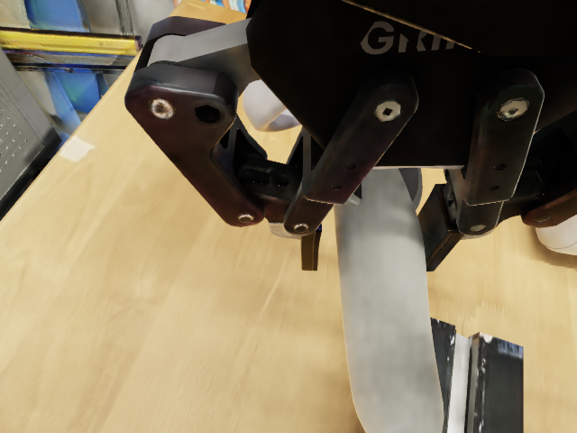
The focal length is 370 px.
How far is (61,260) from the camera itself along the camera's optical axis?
0.28 meters

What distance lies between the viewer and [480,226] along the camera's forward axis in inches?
4.89

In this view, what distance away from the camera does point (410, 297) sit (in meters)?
0.13

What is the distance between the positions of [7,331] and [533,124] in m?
0.32

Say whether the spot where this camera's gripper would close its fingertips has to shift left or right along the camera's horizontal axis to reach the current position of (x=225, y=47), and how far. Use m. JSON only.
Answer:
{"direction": "left", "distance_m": 0.048}

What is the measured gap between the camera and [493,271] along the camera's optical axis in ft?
1.03

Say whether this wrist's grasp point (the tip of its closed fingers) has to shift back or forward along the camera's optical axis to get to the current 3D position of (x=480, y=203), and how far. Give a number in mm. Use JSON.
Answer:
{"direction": "back", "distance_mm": 67}

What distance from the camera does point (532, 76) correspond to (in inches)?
2.88

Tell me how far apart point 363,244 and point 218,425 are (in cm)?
17.3

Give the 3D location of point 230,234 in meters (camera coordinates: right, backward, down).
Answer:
(-0.048, -0.309, 0.015)

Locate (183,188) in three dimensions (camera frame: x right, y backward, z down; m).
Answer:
(-0.092, -0.326, -0.025)

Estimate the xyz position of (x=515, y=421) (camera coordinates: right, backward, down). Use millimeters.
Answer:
(123, -203, 112)

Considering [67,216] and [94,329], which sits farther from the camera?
[67,216]

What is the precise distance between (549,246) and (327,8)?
1.078 feet

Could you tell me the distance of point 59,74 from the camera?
115.6 centimetres

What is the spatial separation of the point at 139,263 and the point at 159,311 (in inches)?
1.66

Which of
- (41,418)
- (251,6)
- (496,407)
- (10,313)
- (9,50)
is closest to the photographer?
(251,6)

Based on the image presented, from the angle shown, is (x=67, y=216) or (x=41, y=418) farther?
(x=67, y=216)

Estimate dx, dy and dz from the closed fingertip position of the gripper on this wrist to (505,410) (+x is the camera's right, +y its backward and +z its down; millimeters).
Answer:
(85, -34, 90)

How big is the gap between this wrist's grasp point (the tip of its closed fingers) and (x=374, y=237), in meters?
0.03

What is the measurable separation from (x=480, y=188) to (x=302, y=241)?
6.4cm

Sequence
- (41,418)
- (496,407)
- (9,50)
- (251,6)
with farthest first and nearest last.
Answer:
(9,50) > (41,418) > (496,407) > (251,6)

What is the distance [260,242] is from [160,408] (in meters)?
0.14

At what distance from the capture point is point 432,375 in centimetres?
12.2

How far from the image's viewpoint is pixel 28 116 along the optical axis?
930 mm

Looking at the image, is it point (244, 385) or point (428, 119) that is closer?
point (428, 119)

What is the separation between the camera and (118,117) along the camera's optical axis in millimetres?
359
